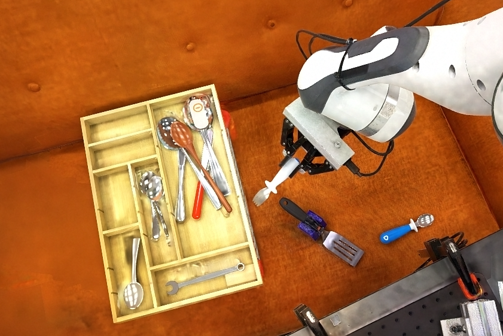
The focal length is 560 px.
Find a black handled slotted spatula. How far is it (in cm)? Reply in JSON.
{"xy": [316, 223], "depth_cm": 124.2}
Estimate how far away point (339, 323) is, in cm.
93.9
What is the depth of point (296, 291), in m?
1.258
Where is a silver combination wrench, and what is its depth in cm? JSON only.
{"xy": [194, 281], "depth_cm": 113.2}
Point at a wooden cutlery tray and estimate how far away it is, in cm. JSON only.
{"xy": [123, 203], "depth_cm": 119.2}
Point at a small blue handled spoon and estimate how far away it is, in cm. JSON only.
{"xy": [401, 231], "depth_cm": 125.5}
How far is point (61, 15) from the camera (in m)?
1.085
